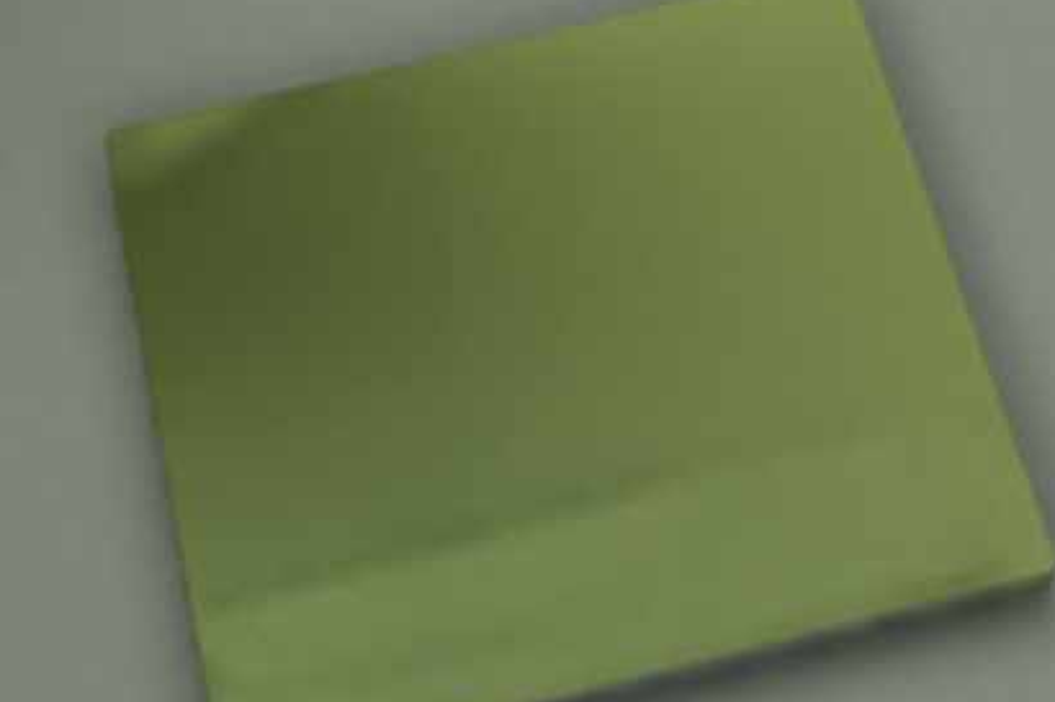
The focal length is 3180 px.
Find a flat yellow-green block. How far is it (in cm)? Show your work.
Pixel: (356, 371)
Opposite edges: (164, 465), (954, 268)
Apparent size = sqrt((954 - 164)**2 + (465 - 268)**2) = 814 px
Actual size ~ 11.8 cm
Depth = focal length * actual size / apparent size = 3180 * 11.8 / 814 = 46.1 cm
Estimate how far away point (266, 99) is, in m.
0.48
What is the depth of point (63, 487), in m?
0.46
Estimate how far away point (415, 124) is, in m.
0.47
